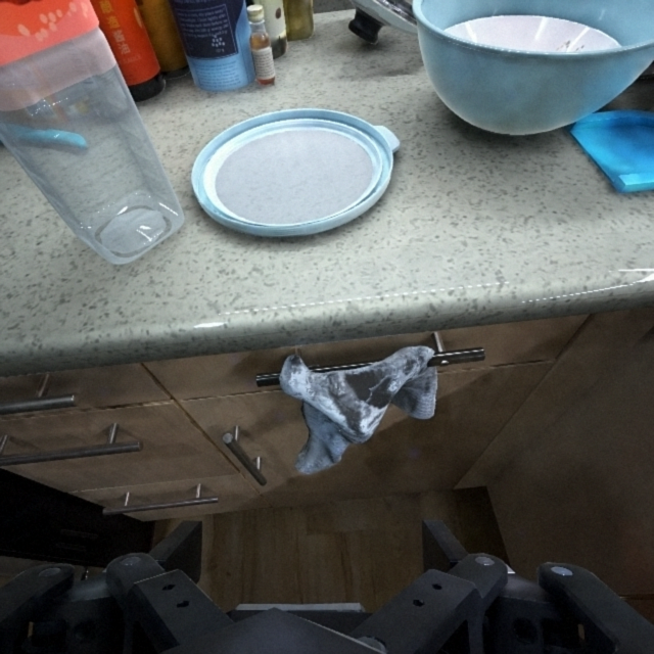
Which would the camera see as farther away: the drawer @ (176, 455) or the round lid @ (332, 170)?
Of the drawer @ (176, 455) and the round lid @ (332, 170), the one farther from the camera is the drawer.
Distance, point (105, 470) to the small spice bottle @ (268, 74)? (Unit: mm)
Measured in 3D, the distance from point (105, 470) to the small spice bottle @ (268, 74) is 602 millimeters.
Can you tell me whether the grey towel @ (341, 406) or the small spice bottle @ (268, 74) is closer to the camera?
Checking the grey towel @ (341, 406) against the small spice bottle @ (268, 74), the one with less depth is the grey towel.
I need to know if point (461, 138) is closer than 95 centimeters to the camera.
yes
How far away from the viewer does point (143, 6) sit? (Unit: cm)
From the lens, point (143, 6) is about 45.4 centimeters away.
